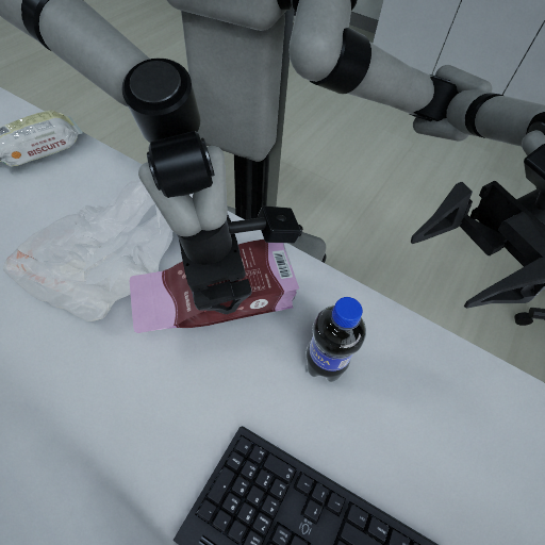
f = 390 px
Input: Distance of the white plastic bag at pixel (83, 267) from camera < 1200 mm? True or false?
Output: true
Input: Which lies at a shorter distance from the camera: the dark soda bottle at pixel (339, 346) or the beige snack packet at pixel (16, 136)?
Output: Of the beige snack packet at pixel (16, 136) and the dark soda bottle at pixel (339, 346), the one nearer the lens is the dark soda bottle.
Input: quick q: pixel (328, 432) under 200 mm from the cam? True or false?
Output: false
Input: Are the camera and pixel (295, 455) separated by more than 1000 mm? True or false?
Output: false
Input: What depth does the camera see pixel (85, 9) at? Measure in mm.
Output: Relative to the camera, pixel (85, 9) sits at a depth of 387 mm.
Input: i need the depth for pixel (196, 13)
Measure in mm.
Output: Pixel (196, 13) is at a depth of 635 mm.
